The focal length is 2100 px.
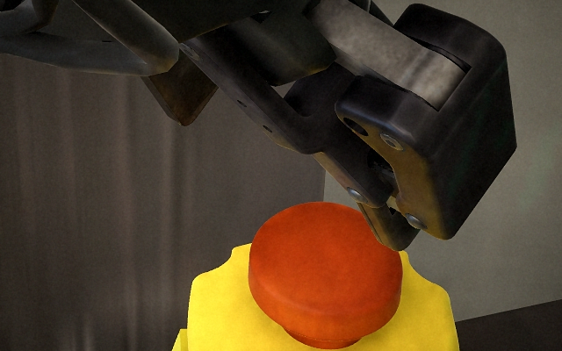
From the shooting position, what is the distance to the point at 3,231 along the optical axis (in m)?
0.87

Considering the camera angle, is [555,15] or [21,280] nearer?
[21,280]

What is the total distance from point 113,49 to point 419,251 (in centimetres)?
95.7

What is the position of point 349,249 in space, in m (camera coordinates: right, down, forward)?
(0.018, 0.020, 0.563)

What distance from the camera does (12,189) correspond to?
85.8cm

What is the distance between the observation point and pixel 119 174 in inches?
34.04

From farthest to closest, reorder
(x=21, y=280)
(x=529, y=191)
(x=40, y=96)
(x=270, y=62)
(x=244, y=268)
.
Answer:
(x=529, y=191)
(x=21, y=280)
(x=40, y=96)
(x=244, y=268)
(x=270, y=62)

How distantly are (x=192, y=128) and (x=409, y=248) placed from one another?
0.41 m

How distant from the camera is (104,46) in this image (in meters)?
0.30

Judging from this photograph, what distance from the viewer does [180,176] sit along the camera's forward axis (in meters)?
0.87

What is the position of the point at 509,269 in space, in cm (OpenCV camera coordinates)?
(14.0, 5.8, 128.3)

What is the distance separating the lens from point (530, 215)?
1.25 meters

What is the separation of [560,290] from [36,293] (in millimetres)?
495

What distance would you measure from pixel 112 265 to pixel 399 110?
1.698ft

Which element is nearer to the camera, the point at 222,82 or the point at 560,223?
the point at 222,82

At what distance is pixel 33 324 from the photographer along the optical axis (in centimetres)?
91.7

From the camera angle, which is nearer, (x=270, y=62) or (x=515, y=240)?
(x=270, y=62)

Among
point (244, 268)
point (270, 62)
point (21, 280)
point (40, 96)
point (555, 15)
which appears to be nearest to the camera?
point (270, 62)

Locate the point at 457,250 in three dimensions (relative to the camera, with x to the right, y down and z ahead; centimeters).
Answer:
(10.6, 4.5, 125.6)

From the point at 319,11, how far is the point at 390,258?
16.9 cm

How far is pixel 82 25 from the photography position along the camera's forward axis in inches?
15.09

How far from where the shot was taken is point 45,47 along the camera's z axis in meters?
0.32

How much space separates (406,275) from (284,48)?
0.20 metres
